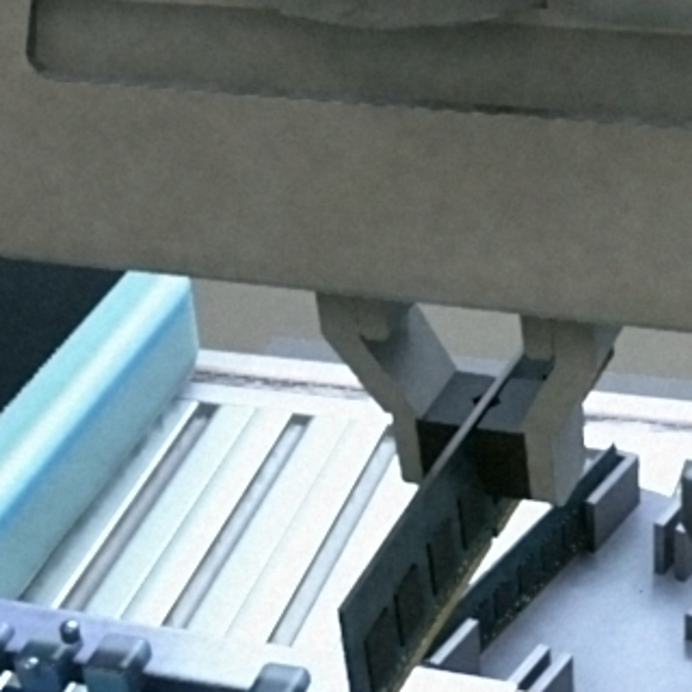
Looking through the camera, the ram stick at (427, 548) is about 38.8 centimetres away.
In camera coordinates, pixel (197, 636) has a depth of 49.8 centimetres.
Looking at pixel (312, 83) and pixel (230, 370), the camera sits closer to pixel (312, 83).
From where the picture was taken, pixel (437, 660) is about 70.2 centimetres away.
